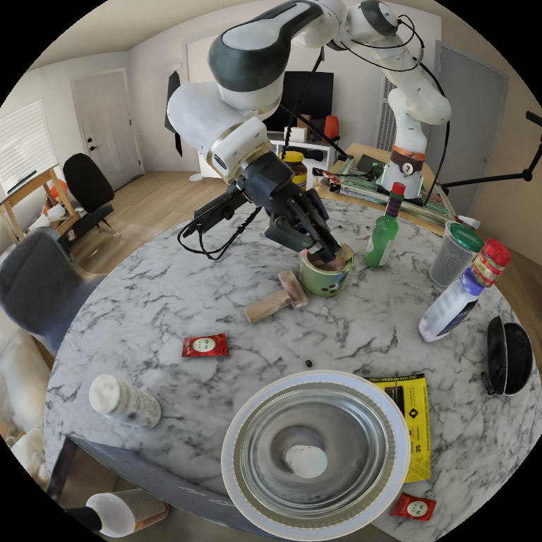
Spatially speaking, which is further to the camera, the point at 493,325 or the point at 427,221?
the point at 427,221

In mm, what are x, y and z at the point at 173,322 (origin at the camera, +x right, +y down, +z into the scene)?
(-161, 84, 328)

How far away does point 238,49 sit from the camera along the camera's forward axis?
143 mm

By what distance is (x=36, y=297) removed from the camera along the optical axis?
560 millimetres

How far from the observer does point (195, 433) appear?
0.684 ft

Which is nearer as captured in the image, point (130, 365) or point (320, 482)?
point (320, 482)

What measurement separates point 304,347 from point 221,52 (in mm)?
395

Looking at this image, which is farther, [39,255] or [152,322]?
[39,255]

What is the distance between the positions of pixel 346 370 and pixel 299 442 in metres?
0.12

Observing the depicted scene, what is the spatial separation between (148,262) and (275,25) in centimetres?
49.0

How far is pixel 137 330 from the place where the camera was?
31.3 cm

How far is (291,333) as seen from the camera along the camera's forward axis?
31.7 cm

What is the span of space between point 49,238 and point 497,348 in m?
1.50

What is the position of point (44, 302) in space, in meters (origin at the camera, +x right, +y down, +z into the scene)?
(-1.035, 0.143, 0.598)

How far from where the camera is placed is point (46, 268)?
627mm

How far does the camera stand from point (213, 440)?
0.20 m

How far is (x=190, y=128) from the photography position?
24.2 centimetres

